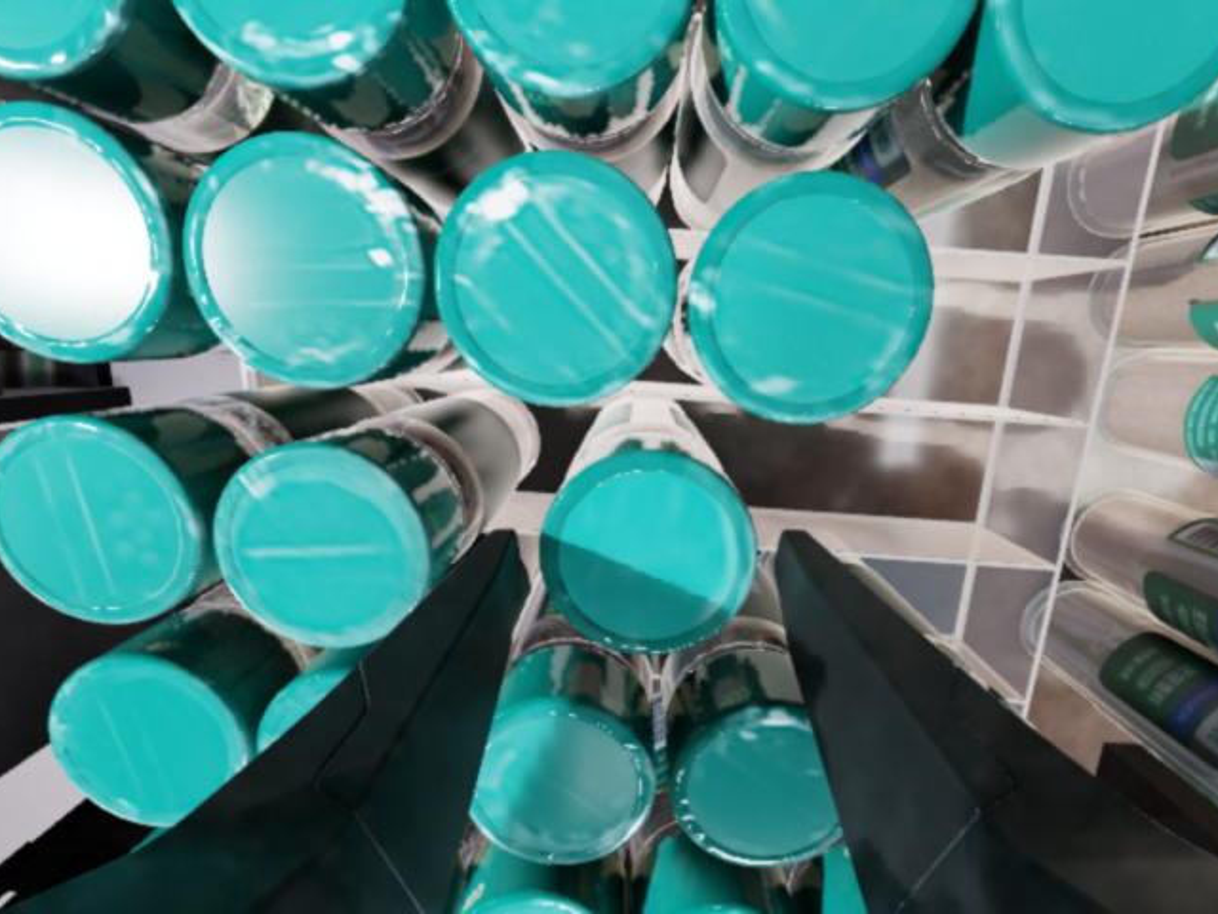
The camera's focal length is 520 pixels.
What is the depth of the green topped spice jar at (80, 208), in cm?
8.3
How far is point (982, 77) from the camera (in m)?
0.09
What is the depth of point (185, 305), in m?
0.09
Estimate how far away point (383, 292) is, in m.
0.09
